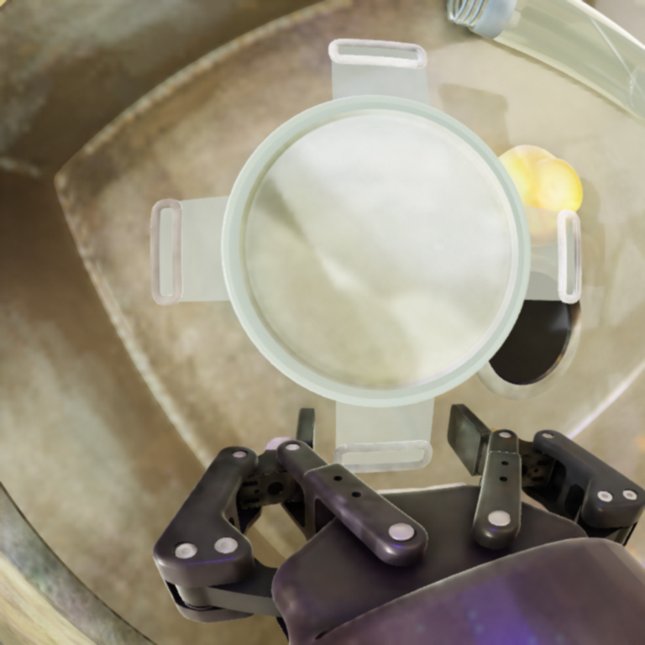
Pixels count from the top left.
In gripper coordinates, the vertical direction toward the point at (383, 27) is up.
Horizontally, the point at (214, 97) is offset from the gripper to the left.
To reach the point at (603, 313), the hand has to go right.
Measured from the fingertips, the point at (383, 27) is 26 centimetres away.
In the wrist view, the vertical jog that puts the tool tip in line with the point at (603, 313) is 5 centimetres up.
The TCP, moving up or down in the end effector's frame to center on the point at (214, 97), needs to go 20 centimetres up.
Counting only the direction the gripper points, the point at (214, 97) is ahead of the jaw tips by 4 centimetres.
